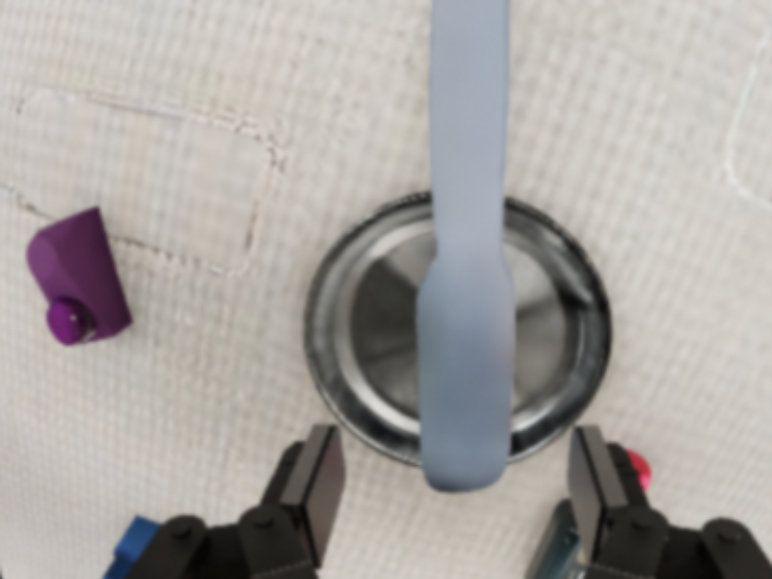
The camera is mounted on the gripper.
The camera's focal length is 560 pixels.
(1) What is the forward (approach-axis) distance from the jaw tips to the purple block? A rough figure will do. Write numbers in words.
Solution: Four inches.
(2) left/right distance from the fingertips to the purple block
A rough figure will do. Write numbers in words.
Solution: Left seven inches.
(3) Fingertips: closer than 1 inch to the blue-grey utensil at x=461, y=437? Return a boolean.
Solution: False
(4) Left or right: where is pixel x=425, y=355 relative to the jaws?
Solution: Left.
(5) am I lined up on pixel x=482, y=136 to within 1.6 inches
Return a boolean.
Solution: False
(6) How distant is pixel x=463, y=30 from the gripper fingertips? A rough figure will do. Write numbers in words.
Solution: Five inches.
